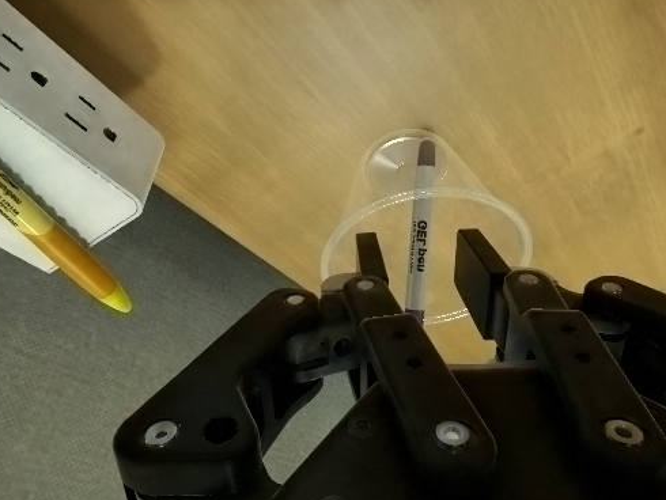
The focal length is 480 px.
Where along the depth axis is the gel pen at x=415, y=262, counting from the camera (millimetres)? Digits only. 255
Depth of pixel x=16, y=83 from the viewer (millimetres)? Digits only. 159
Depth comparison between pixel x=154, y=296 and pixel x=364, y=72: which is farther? pixel x=154, y=296
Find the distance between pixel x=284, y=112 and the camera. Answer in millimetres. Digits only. 252
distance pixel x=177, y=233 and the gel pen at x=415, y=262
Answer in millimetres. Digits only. 232
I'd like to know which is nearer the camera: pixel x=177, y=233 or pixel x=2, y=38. pixel x=2, y=38
